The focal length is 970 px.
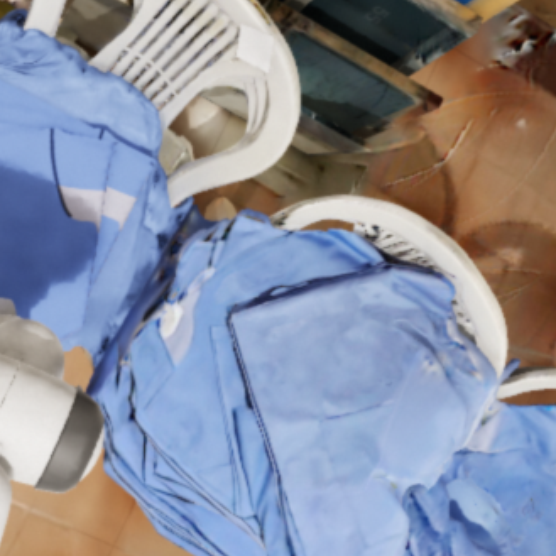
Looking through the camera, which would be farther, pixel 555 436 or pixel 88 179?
pixel 555 436

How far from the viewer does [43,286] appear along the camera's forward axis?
155.0 cm

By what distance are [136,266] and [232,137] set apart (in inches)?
27.02

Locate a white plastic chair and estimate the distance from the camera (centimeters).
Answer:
(480, 301), 146.1 centimeters

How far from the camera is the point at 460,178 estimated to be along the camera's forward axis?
243.2cm

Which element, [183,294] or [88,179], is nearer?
[183,294]

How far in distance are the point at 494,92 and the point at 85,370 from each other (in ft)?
4.018

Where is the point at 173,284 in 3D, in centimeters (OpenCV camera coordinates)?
(-16.7, 0.9, 153.0)

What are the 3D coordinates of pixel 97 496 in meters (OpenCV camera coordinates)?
(-0.406, 0.484, 2.194)

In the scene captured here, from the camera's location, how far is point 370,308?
1.449m

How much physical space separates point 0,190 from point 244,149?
40.6cm

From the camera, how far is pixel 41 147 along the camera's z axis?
5.052 feet

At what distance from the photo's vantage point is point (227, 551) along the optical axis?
1.565 m

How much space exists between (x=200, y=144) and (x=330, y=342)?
0.922 m

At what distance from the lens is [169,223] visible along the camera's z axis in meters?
1.656

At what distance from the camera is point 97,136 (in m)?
1.573

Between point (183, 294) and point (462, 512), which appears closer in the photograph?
point (183, 294)

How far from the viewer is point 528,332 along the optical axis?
2.508 metres
